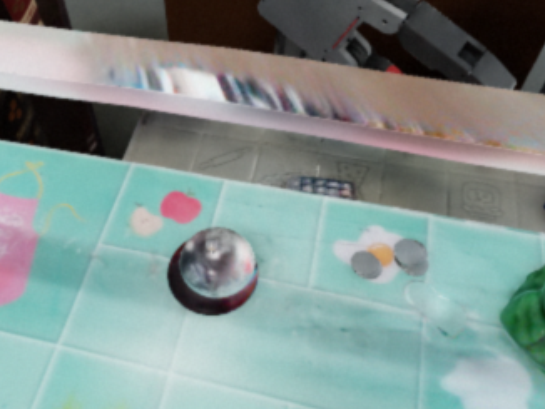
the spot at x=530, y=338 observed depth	0.487m.
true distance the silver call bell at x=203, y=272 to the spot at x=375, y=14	0.370m.
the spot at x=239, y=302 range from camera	0.508m.
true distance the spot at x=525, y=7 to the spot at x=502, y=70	1.205m.
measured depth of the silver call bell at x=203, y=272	0.486m.
